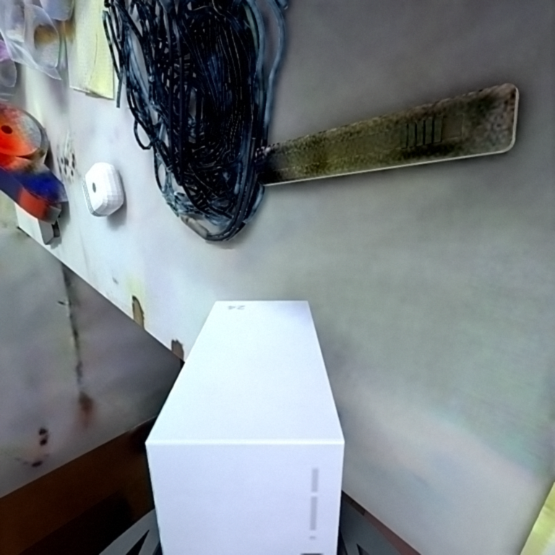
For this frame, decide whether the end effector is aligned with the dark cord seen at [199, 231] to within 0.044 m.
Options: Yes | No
No
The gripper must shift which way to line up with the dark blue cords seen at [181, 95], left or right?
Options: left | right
left
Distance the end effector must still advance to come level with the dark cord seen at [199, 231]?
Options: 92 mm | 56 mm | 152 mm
152 mm
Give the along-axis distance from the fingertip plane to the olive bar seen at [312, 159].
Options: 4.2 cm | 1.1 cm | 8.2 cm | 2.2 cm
8.2 cm
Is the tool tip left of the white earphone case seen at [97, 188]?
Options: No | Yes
No
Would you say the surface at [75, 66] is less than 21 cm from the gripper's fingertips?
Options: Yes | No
No
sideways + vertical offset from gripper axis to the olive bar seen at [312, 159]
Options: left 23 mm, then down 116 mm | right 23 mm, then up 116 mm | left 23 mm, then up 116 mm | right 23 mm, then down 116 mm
right 23 mm, then up 116 mm
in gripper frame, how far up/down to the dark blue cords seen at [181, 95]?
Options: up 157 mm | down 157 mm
up 157 mm
